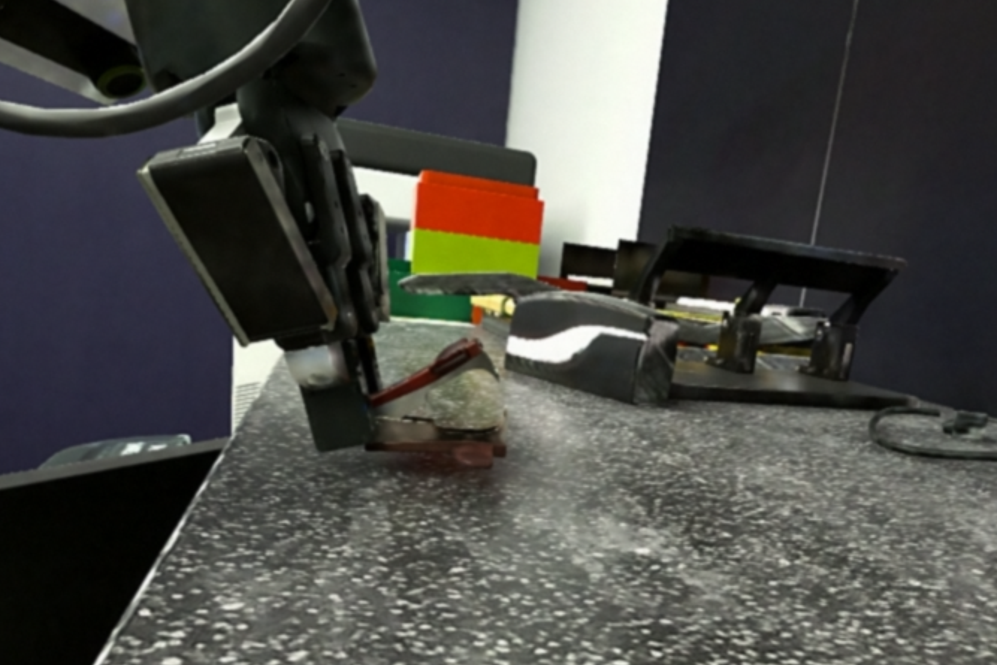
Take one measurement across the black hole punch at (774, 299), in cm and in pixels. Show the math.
Actual span ≈ 14.0 cm
Edges: (768, 404), (778, 239)
Span in the image = √((778 - 768)² + (404 - 239)²) = 165 px
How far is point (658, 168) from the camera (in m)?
1.306
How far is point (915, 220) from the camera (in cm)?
71.6
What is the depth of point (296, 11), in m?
0.146
